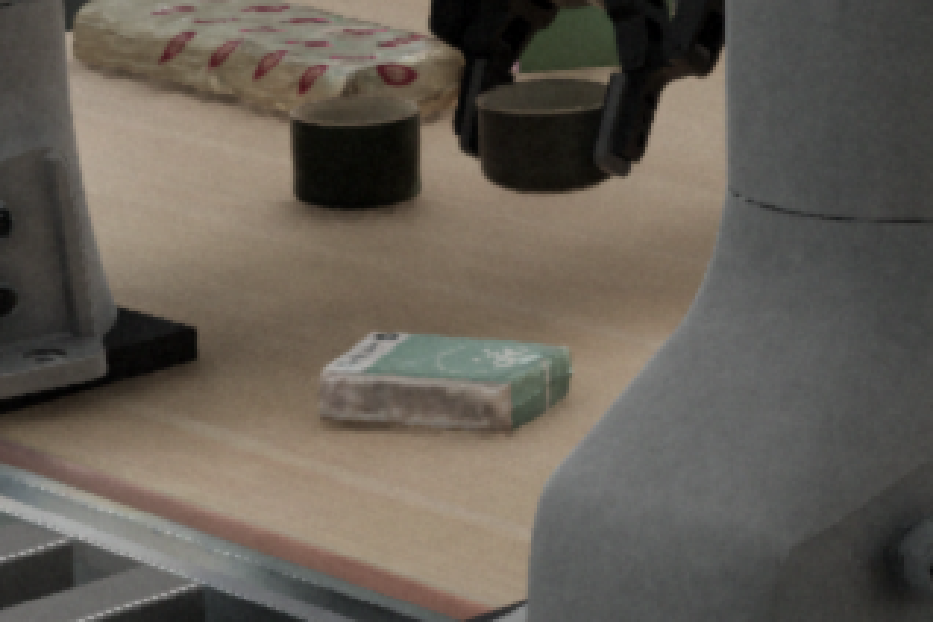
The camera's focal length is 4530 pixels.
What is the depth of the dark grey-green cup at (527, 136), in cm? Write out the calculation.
True size ≈ 4.8 cm
Opposite edges: (478, 136), (594, 136)
Size in pixels = 594 - 478 = 116 px
Depth = focal length * true size / size in pixels = 4530 * 4.8 / 116 = 187.4 cm
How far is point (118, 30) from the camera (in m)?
2.28
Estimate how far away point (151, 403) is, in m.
1.73
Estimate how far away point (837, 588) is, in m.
1.33
